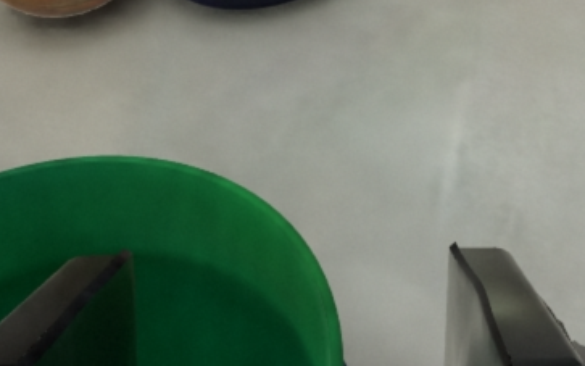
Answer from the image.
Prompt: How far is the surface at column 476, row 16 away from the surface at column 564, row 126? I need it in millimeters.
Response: The distance is about 60 millimeters.

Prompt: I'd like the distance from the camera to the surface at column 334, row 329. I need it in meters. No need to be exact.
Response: Roughly 0.11 meters.

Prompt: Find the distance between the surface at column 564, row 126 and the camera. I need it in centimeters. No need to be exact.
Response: About 27 centimeters from the camera.

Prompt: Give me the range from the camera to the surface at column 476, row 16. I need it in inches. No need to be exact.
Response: The camera is 12 inches from the surface at column 476, row 16.

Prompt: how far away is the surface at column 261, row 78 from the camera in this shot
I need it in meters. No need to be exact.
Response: It's roughly 0.31 meters from the lens.

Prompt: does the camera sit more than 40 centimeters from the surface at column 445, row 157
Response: Nope

